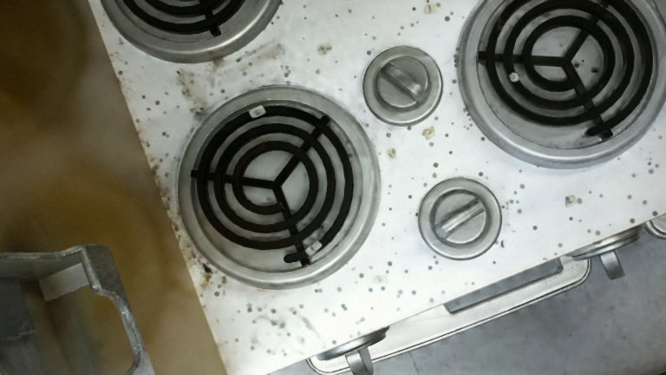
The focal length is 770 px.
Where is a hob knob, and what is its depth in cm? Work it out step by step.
Pixel: (467, 221)
Endpoints: (431, 218), (486, 218)
Span in pixels = 486 - 431 = 55 px
Physical span ≈ 3.4 cm
Distance from the camera = focal length × physical span / span in pixels = 770 × 3.4 / 55 = 47.6 cm
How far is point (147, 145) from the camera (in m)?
0.524
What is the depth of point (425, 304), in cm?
49.5
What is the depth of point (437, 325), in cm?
62.0
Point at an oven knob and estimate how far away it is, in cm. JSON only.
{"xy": [362, 365], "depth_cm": 52.8}
